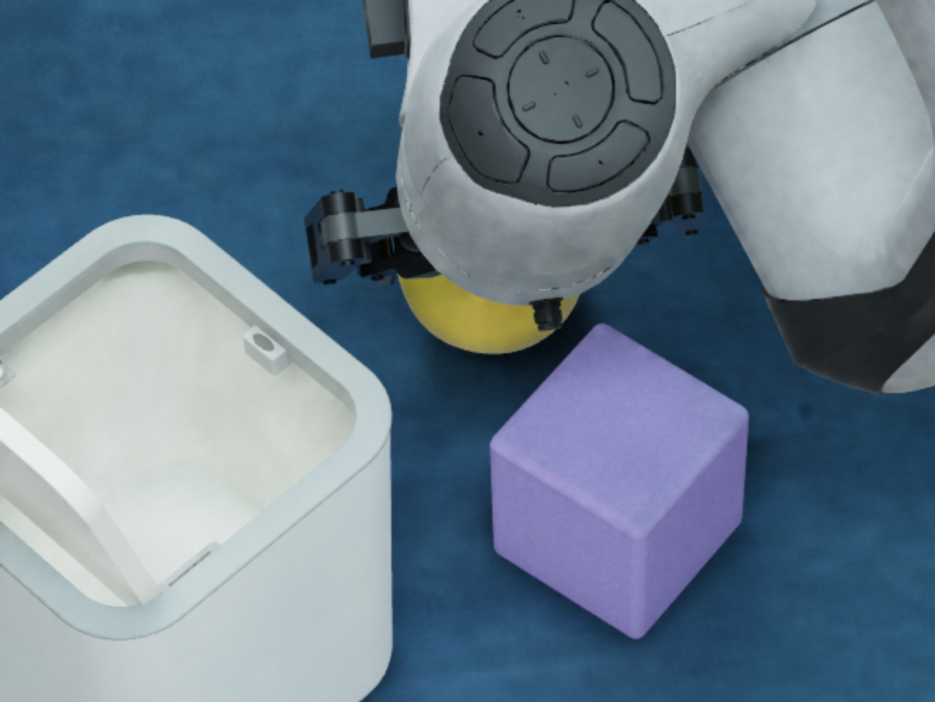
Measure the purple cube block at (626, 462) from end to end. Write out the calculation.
Physical span ≈ 10.0 cm
Endpoints: (549, 586), (685, 371)
Span in pixels = √((685 - 549)² + (586 - 371)²) = 254 px
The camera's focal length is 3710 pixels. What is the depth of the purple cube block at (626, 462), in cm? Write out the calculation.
Distance = focal length × physical span / span in pixels = 3710 × 10.0 / 254 = 146.1 cm
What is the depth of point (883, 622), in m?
1.415
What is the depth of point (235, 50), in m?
1.558
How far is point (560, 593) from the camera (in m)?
1.416
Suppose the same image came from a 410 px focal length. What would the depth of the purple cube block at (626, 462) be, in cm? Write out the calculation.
Distance = focal length × physical span / span in pixels = 410 × 10.0 / 254 = 16.1 cm
